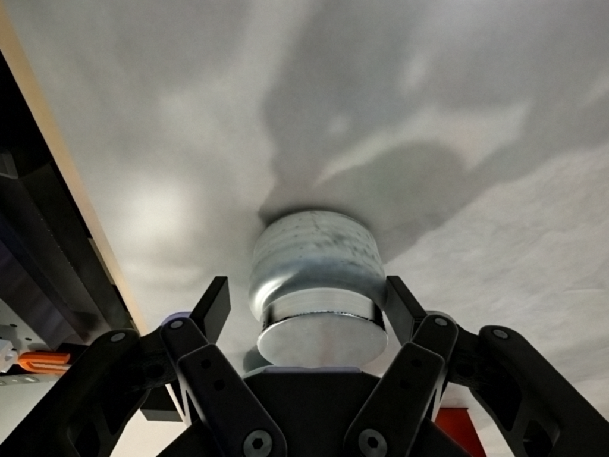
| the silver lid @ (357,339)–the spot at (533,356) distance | 0.062 metres |
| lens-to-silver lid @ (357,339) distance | 0.118 metres |
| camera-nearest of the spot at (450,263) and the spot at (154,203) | The spot at (154,203) |
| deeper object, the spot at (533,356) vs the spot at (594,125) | The spot at (594,125) |
